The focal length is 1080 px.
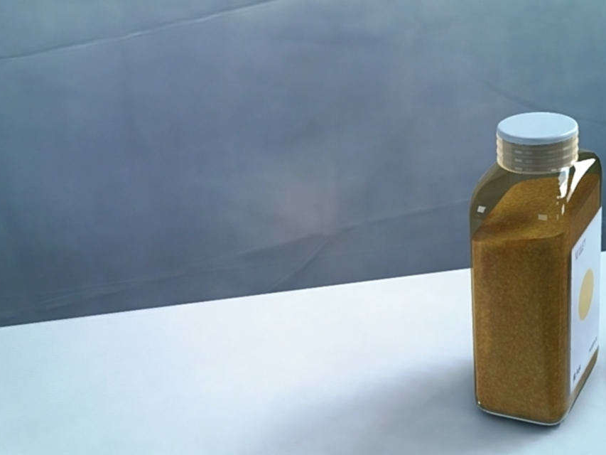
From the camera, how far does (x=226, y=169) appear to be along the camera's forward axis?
3.472 ft

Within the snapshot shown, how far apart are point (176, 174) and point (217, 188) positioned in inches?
1.67

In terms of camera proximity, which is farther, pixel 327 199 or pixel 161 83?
pixel 327 199

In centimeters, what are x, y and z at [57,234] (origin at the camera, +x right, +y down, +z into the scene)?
(-24.0, 0.7, 105.9)

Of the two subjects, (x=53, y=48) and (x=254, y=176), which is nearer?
(x=53, y=48)

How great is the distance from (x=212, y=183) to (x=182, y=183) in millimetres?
29

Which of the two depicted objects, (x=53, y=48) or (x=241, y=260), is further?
(x=241, y=260)

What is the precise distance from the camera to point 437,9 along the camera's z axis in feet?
3.322

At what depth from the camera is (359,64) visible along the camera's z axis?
1029 millimetres

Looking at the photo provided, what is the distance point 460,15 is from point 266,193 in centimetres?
25.4

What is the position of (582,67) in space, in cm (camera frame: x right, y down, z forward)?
(27.2, -15.5, 105.1)

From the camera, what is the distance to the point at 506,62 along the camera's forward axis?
3.414 feet

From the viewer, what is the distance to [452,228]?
111.1 cm

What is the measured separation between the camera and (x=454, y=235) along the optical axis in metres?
1.115

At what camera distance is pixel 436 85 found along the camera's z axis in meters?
1.044

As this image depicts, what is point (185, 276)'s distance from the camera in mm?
1098

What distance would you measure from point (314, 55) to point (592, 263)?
1.638ft
